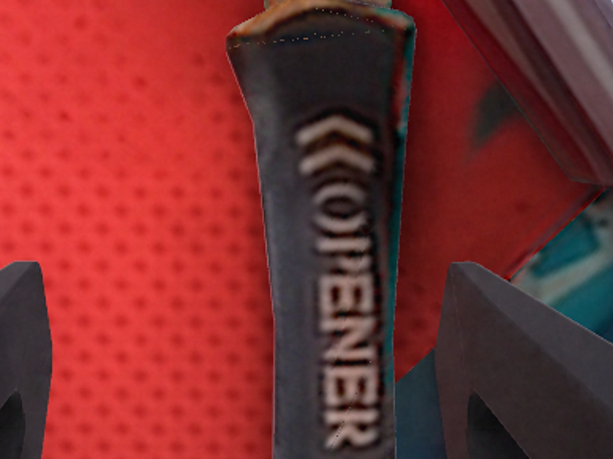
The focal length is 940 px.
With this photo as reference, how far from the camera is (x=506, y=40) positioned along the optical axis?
11.4cm

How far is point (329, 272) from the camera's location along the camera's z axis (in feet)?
0.435

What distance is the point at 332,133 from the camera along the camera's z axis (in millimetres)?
131

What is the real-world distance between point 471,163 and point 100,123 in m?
0.056

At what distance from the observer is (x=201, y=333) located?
142mm

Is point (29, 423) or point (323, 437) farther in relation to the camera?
point (323, 437)

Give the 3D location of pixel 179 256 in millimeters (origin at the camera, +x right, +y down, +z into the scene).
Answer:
(-19, 4, 141)

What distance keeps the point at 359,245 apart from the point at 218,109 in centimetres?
2.9

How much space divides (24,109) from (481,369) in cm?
8.1

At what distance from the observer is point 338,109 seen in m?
0.130

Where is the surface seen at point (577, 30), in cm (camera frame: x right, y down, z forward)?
(2.4, -1.7, 8.4)

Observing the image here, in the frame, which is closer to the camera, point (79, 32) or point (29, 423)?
point (29, 423)

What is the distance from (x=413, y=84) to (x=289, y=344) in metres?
0.043

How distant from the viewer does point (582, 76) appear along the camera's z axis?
91 mm

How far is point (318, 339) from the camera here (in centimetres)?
13.4

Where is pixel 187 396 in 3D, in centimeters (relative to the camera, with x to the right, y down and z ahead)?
(-1.8, 2.6, 14.3)

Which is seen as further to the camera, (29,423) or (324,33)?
(324,33)

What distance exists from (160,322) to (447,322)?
0.055 metres

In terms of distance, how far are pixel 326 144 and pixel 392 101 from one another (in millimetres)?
11

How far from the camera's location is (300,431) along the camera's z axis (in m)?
0.135

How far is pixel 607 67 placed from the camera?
0.274 feet
